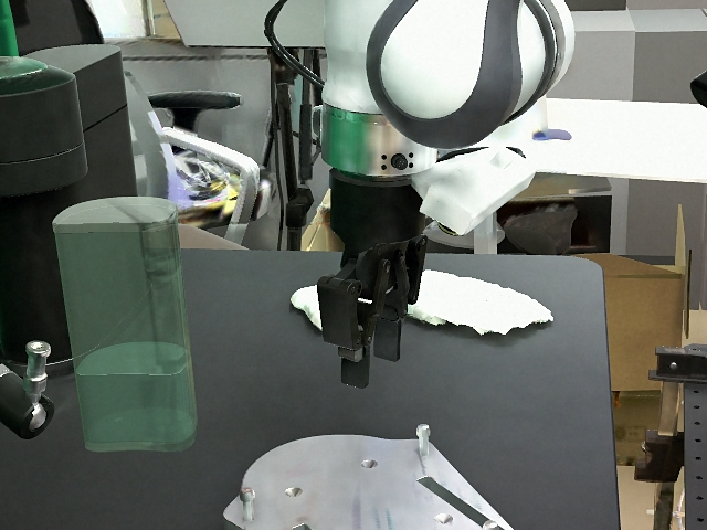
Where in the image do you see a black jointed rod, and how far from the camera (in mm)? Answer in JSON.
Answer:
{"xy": [22, 402], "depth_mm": 760}

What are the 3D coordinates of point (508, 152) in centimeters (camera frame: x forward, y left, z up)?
(87.9, -12.0, 8.7)

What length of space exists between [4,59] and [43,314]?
0.25 meters

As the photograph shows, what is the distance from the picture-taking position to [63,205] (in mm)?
1112

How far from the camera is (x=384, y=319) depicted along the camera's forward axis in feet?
3.06

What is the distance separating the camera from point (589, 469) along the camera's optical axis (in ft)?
3.05

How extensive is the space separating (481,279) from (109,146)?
458 millimetres

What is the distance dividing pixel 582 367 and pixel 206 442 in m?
0.38

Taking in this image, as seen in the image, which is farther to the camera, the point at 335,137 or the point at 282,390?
the point at 282,390

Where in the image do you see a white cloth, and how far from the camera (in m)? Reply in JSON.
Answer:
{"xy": [445, 306], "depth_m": 1.229}

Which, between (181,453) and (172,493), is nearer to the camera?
(172,493)

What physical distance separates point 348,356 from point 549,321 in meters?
0.40

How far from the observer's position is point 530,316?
119.4cm

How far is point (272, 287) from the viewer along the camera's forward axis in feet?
4.44

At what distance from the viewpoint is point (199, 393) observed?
3.590 feet

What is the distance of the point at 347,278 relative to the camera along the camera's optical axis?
2.761 feet

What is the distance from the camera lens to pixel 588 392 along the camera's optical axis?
1.06 meters

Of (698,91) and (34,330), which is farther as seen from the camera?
(34,330)

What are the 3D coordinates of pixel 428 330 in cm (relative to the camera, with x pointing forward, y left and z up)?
(121.2, -8.0, -7.0)
